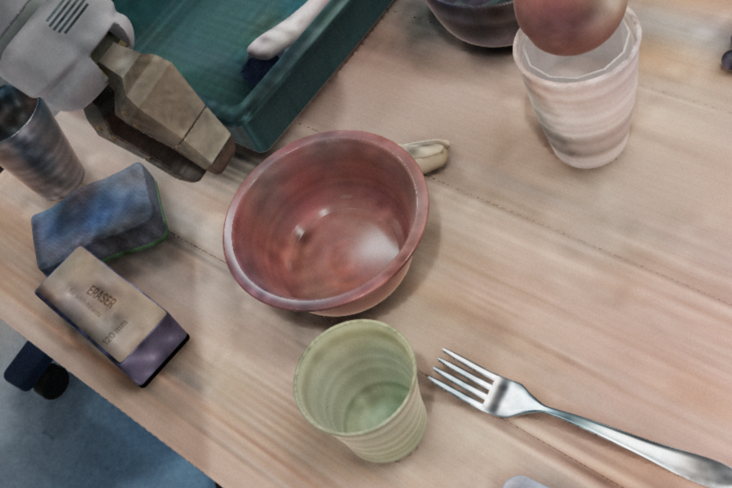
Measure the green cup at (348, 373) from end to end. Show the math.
True size ≈ 9.9 cm
Endpoints: (307, 346), (426, 425)
Size in pixels = √((426 - 307)² + (425 - 346)²) = 143 px
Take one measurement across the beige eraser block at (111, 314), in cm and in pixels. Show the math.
True size ≈ 5.6 cm
Endpoints: (89, 341), (136, 287)
Size in pixels = √((136 - 89)² + (341 - 287)²) = 72 px
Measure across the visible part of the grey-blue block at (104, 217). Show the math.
True size ≈ 11.8 cm
Endpoints: (33, 241), (160, 199)
Size in pixels = √((160 - 33)² + (241 - 199)²) = 134 px
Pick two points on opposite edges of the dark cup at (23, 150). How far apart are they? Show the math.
True size ≈ 6.6 cm
Endpoints: (8, 171), (52, 114)
Size in pixels = √((52 - 8)² + (171 - 114)²) = 72 px
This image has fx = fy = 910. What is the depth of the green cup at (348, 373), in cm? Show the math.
Depth = focal length × true size / size in pixels = 910 × 9.9 / 143 = 63.0 cm
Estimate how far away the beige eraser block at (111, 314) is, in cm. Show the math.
Depth = focal length × true size / size in pixels = 910 × 5.6 / 72 = 70.8 cm
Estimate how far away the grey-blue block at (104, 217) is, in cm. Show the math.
Depth = focal length × true size / size in pixels = 910 × 11.8 / 134 = 80.1 cm
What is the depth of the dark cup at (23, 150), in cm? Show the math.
Depth = focal length × true size / size in pixels = 910 × 6.6 / 72 = 83.4 cm
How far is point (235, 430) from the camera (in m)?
0.68
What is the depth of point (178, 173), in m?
0.70
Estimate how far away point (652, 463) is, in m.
0.57
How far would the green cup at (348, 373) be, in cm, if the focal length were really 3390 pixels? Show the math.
Depth = focal length × true size / size in pixels = 3390 × 9.9 / 143 = 234.7 cm
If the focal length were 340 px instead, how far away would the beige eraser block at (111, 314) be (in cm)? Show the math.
Depth = focal length × true size / size in pixels = 340 × 5.6 / 72 = 26.4 cm
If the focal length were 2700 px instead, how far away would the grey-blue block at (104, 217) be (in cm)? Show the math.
Depth = focal length × true size / size in pixels = 2700 × 11.8 / 134 = 237.8 cm
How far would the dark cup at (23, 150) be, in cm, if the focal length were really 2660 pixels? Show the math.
Depth = focal length × true size / size in pixels = 2660 × 6.6 / 72 = 243.8 cm
